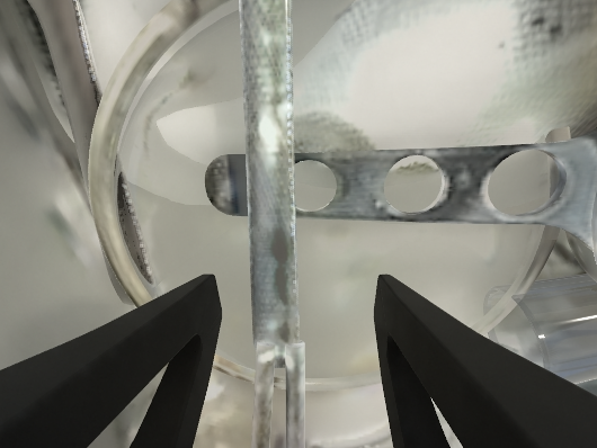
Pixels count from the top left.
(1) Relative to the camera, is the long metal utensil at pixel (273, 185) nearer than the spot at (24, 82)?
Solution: yep
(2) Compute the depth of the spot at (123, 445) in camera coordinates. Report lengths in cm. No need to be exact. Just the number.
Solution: 13
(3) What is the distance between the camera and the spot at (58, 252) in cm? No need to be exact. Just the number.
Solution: 11
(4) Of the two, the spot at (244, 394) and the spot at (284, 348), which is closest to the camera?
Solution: spot at (284, 348)
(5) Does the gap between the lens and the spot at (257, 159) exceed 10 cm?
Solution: nope
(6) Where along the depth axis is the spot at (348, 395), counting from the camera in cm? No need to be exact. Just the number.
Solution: 16
